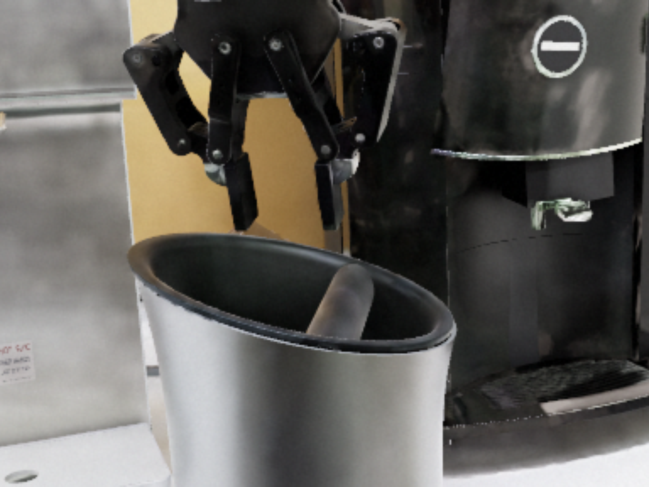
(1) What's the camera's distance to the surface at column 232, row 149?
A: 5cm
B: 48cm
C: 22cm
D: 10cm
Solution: B
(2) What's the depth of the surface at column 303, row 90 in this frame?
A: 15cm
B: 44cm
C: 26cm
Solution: B
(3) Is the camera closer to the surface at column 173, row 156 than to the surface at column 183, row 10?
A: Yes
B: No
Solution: B
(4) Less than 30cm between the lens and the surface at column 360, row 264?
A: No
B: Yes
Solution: A
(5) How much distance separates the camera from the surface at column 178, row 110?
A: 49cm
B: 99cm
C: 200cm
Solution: A
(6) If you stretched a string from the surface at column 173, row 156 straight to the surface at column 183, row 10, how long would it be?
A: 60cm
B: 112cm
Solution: A
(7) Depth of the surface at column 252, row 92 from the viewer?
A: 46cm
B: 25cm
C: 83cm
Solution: A
